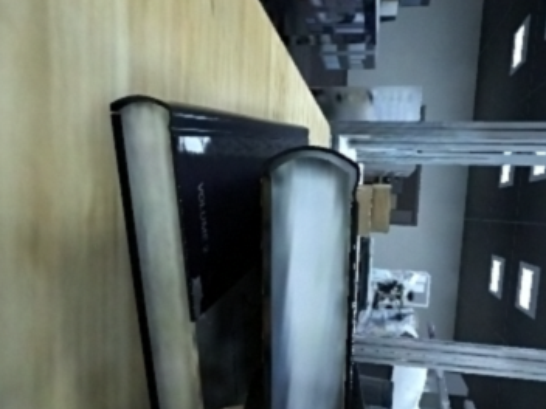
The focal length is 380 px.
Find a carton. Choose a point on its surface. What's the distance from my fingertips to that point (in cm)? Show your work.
Where the fingertips would meet: pixel (306, 379), depth ~ 17.0 cm
Carton: pixel (377, 200), depth ~ 153.7 cm
Ahead = object depth - fingertip depth = 153.7 - 17.0 = 136.7 cm
Right of the fingertips ~ 24.8 cm
Down from the fingertips ~ -28.5 cm
Distance = sqrt(ahead**2 + right**2 + down**2) = sqrt(136.7**2 + 24.8**2 + (-28.5)**2) = 141.8 cm
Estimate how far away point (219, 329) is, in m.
0.211
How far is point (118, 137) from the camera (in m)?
0.162
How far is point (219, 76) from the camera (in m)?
0.256
